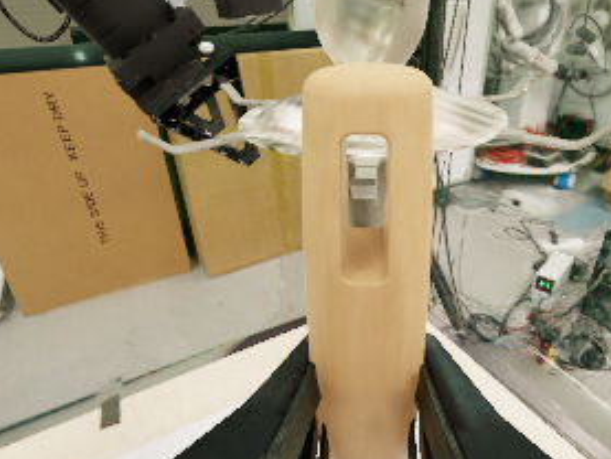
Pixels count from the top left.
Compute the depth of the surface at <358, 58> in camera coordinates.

115 mm

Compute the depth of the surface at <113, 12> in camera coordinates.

278 mm

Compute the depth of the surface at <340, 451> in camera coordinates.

87 mm

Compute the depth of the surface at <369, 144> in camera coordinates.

102 mm

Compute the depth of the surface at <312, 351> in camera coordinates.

78 mm

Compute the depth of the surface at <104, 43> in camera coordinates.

292 mm

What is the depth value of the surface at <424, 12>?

112 mm

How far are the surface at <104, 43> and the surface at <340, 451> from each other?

298 mm

